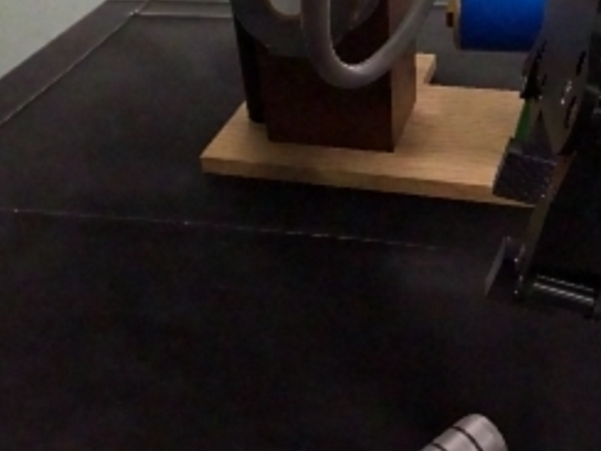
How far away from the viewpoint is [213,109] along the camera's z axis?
1.535ft

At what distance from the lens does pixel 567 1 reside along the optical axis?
0.549 ft

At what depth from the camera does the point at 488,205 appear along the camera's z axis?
36.5 cm

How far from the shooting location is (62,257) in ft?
1.198

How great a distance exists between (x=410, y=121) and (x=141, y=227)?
14.6 centimetres

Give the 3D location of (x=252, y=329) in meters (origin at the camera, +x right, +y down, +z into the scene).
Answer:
(-0.018, 0.040, 0.315)

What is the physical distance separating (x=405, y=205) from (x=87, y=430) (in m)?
0.170

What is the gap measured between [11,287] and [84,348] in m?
0.058

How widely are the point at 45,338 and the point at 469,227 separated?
0.602 ft

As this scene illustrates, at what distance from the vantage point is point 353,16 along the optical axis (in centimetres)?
31.6

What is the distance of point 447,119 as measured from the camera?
16.05 inches

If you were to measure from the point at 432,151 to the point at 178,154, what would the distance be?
13.8 cm

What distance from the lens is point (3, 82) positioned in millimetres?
524

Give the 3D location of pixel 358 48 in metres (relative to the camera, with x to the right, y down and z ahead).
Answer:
(0.027, -0.081, 0.358)

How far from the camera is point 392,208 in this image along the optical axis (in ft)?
1.216

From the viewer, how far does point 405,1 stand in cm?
37.2

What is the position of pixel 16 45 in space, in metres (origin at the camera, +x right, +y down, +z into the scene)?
(-0.354, -0.227, 1.015)
